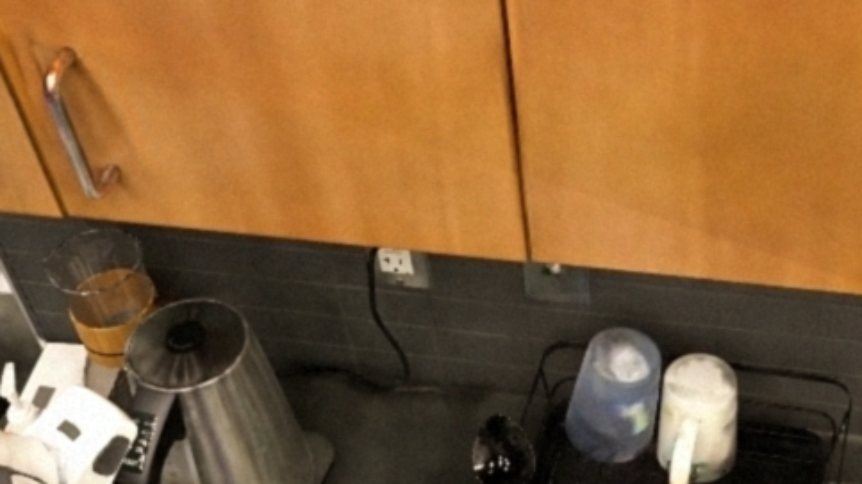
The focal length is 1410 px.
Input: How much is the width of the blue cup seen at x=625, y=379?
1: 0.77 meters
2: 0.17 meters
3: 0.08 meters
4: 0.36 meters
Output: 3
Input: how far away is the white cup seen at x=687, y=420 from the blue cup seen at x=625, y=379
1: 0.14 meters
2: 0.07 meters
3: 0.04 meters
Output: 2
